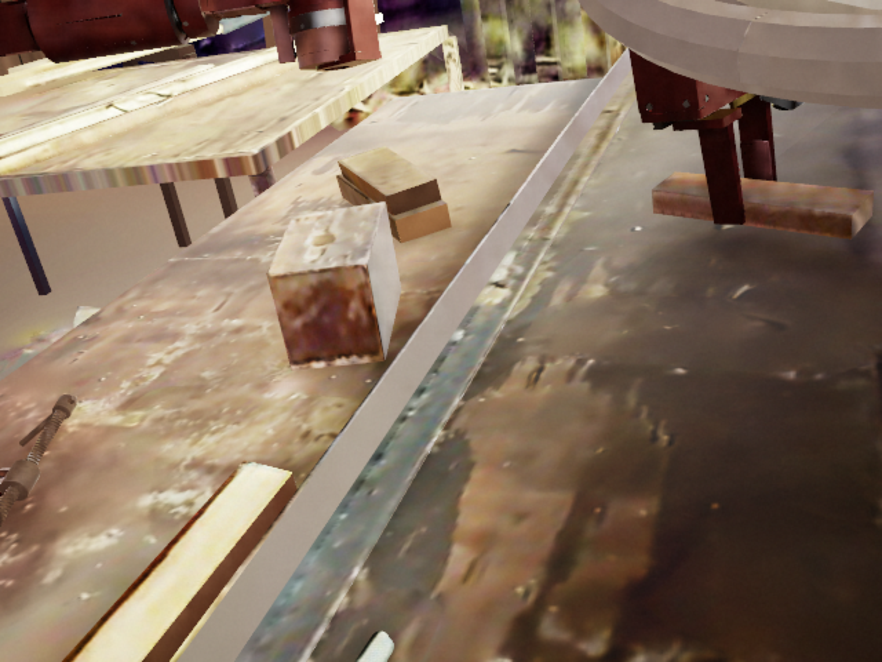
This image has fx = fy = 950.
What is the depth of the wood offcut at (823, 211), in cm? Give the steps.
Actual size ≈ 8.3 cm
Endpoints: (743, 203), (872, 216)
Size in the image = √((872 - 743)² + (216 - 203)²) = 130 px
Depth = focal length × actual size / size in the image = 950 × 8.3 / 130 = 60.7 cm
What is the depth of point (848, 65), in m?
0.07
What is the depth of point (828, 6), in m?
0.12
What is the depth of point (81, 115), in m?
2.07
